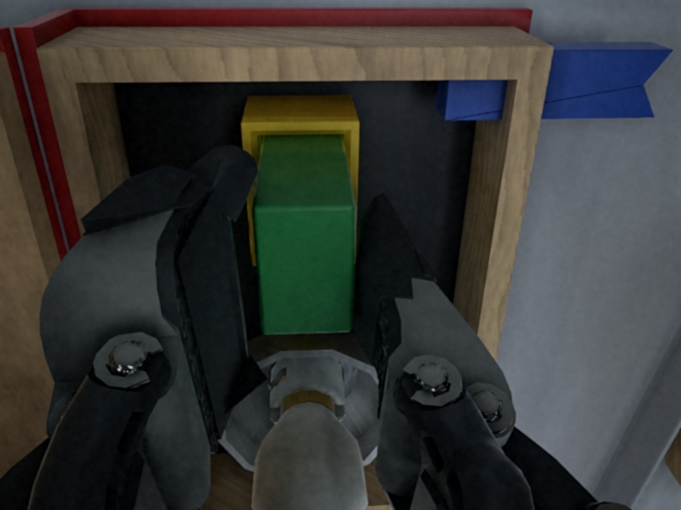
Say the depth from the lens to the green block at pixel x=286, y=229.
The green block at pixel x=286, y=229 sits about 108 mm away.

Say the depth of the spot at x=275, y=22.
The spot at x=275, y=22 sits about 145 mm away.

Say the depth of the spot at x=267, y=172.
The spot at x=267, y=172 sits about 118 mm away.

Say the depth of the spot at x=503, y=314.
The spot at x=503, y=314 sits about 162 mm away.

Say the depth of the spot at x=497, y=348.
The spot at x=497, y=348 sits about 168 mm away.

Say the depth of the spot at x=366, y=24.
The spot at x=366, y=24 sits about 146 mm away.

